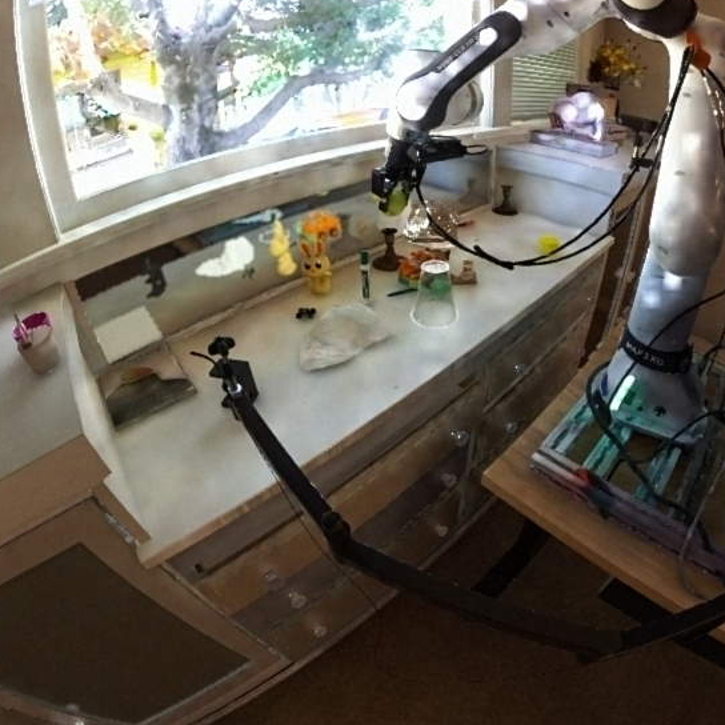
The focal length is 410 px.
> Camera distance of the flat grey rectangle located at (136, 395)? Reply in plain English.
About 67 cm from the camera.
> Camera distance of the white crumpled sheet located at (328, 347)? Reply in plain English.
About 75 cm from the camera.
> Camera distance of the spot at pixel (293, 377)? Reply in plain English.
About 71 cm from the camera.
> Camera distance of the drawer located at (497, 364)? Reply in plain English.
About 87 cm from the camera.
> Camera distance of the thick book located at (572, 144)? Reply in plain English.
About 113 cm from the camera.
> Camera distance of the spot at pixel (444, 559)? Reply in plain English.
About 126 cm from the camera.
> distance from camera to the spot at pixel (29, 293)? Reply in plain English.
Looks like 58 cm.
